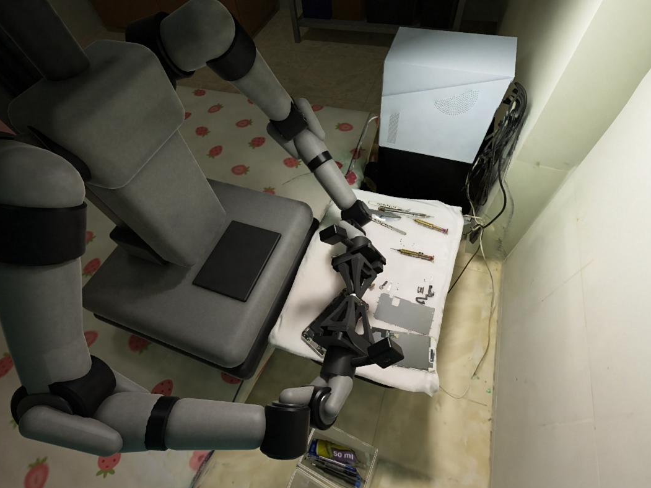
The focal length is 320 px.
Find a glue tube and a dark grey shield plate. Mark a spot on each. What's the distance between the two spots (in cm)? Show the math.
Glue tube: pixel (334, 452), depth ≈ 79.6 cm
Dark grey shield plate: pixel (422, 321), depth ≈ 72.5 cm
Gap across the image ≈ 40.0 cm
Depth gap = 79.6 − 72.5 = 7.1 cm
Total distance = √(gap across the image² + depth gap²) = √(40.0² + 7.1²) = 40.6 cm
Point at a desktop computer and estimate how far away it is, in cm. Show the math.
Position in the image: (422, 80)
Opposite edges: (381, 90), (501, 101)
Apparent span = √((501 − 381)² + (101 − 90)²) = 121 px
Physical span ≈ 27.1 cm
Depth = focal length × physical span / apparent span = 320 × 27.1 / 121 = 71.7 cm
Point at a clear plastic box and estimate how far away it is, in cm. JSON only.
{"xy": [332, 433], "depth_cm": 82.8}
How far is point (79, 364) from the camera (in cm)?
38.9
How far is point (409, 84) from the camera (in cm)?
74.3
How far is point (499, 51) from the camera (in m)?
0.705
